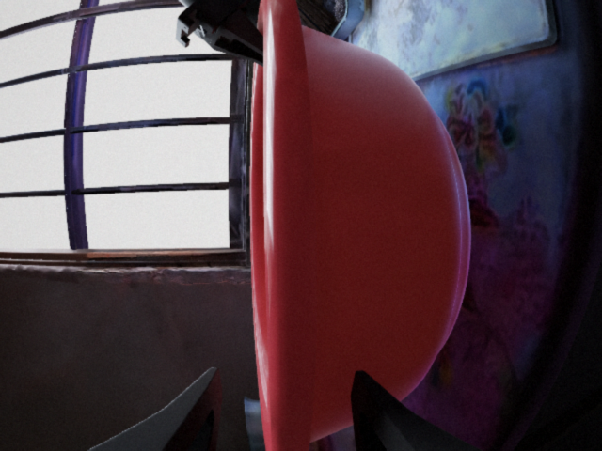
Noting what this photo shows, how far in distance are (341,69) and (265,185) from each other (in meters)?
0.076

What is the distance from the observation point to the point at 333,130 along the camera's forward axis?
10.6 cm

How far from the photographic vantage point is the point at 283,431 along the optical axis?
8.3cm

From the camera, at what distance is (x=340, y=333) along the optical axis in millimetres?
104

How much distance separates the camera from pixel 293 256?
0.241ft

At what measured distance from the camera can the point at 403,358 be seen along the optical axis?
0.124 meters

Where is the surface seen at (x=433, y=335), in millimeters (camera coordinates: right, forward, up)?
(60, 128, -51)

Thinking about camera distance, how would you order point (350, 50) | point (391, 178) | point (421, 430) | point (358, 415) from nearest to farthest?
point (421, 430), point (358, 415), point (391, 178), point (350, 50)

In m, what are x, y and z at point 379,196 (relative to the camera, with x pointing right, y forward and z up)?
(0.028, 0.109, 0.010)

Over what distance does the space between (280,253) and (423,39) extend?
0.288 meters

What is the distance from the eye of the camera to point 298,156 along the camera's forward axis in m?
0.075

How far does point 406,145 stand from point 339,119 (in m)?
0.032

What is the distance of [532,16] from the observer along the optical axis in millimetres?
125

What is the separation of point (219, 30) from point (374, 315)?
231 mm

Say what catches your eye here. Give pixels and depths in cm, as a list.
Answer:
- red plastic basin (325, 311): 10.0 cm

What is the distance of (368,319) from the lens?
0.109 metres

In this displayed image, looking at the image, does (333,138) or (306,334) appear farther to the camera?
(333,138)

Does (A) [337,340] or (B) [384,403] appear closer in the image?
(B) [384,403]
